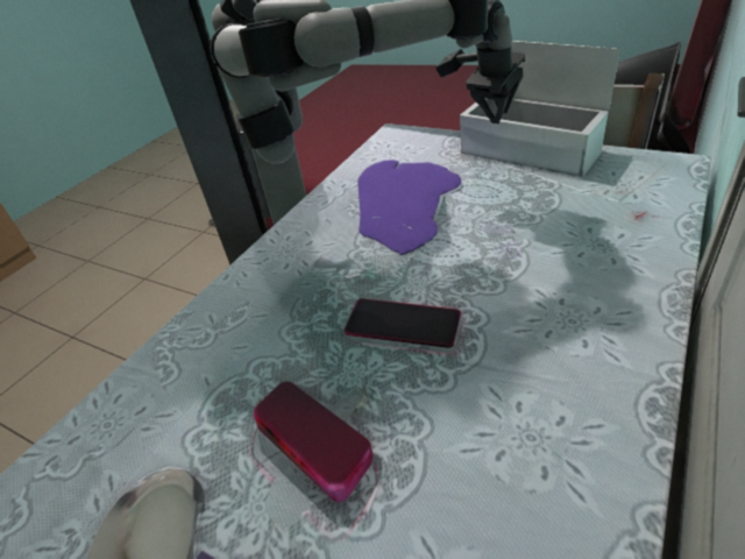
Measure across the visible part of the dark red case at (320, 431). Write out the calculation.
Real size ≈ 7.5 cm
Edges: (292, 462), (336, 415)
Size in the image = √((336 − 292)² + (462 − 415)²) = 64 px
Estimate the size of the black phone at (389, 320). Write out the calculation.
Real size ≈ 17.1 cm
Edges: (349, 315), (458, 329)
Size in the image = √((458 − 349)² + (329 − 315)²) = 110 px
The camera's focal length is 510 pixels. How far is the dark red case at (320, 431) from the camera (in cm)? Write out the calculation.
Distance from the camera = focal length × real size / size in the image = 510 × 7.5 / 64 = 59.8 cm
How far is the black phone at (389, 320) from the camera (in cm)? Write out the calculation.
Distance from the camera = focal length × real size / size in the image = 510 × 17.1 / 110 = 79.3 cm
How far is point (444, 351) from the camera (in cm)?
74.9
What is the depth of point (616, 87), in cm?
113.4
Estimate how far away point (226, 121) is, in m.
1.10
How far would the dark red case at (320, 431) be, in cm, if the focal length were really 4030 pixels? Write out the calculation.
Distance from the camera = focal length × real size / size in the image = 4030 × 7.5 / 64 = 472.3 cm
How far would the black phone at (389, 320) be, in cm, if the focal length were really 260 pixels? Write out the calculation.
Distance from the camera = focal length × real size / size in the image = 260 × 17.1 / 110 = 40.4 cm
